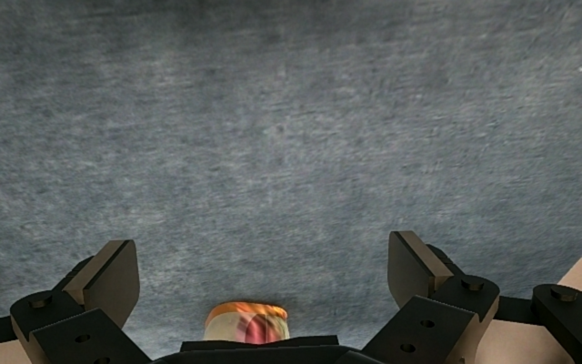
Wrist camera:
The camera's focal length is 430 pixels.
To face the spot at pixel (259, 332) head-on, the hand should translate 0.7 centimeters to the left and 12.2 centimeters down.
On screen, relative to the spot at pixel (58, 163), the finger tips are lower.
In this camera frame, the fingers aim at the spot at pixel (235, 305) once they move down.
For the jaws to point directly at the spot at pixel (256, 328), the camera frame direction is down.
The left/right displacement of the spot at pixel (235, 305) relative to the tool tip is 2.5 centimeters to the left.
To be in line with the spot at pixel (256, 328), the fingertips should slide 0.9 centimeters to the left.
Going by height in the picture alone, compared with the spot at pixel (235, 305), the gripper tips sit higher.
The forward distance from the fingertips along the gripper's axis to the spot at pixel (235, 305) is 15.8 centimeters.
